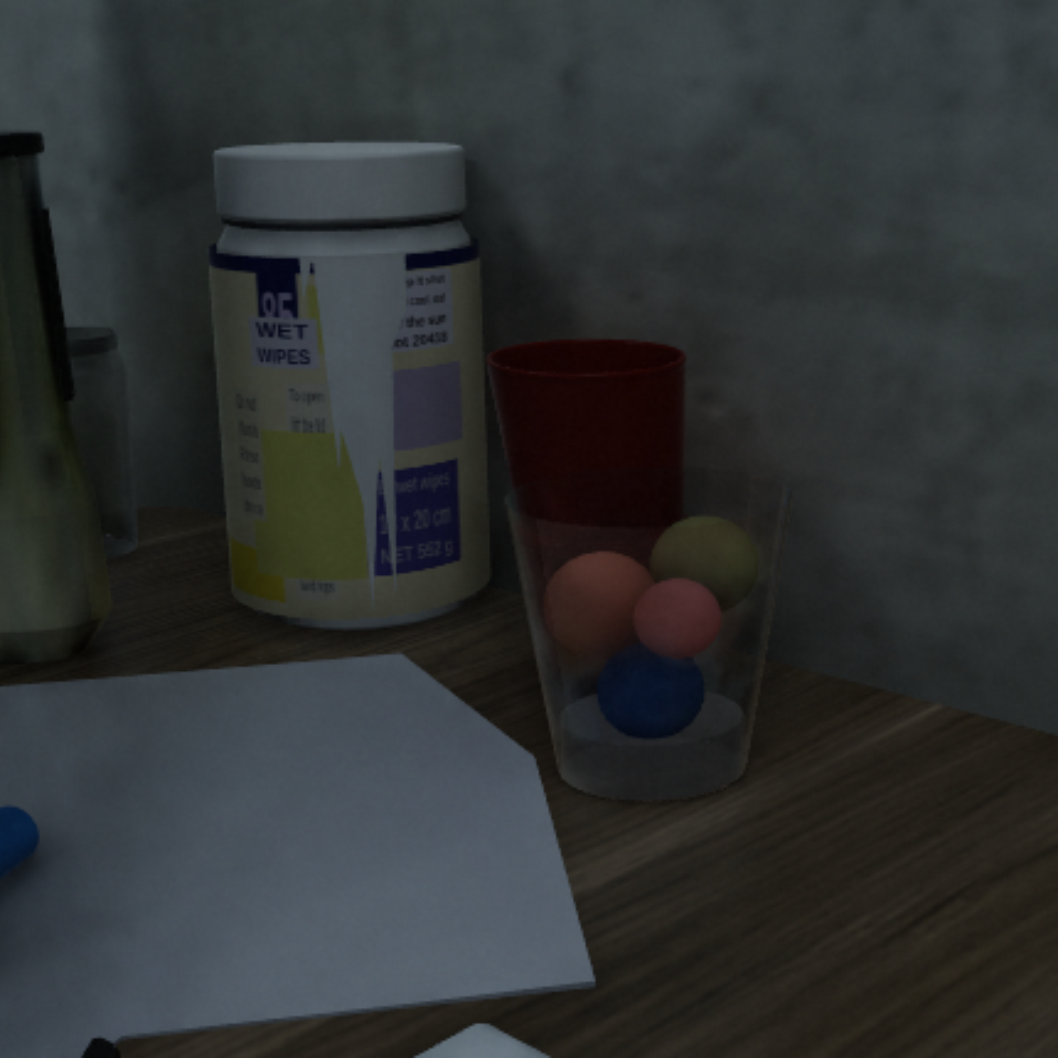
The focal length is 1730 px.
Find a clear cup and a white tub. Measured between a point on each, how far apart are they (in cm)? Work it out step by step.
Clear cup: at (668, 633), depth ≈ 54.9 cm
White tub: at (375, 547), depth ≈ 73.8 cm
Gap in the image plane ≈ 12.6 cm
Depth gap = 73.8 - 54.9 = 18.9 cm
Distance = √(gap in the image plane² + depth gap²) = √(12.6² + 18.9²) = 22.7 cm
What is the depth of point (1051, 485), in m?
0.612
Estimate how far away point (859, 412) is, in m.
0.662
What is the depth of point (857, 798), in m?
0.574
